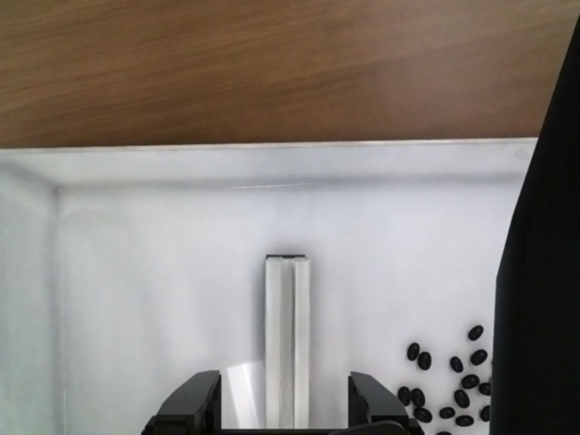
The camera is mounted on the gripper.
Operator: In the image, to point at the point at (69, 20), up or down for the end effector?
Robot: up
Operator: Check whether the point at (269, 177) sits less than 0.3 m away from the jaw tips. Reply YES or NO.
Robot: YES
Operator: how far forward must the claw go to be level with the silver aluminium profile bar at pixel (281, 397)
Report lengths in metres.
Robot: 0.008
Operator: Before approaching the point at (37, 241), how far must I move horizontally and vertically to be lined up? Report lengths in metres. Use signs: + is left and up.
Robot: (+0.117, +0.068)
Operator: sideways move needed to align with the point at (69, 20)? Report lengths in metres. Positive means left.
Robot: +0.107
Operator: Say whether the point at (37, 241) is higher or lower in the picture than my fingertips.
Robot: higher
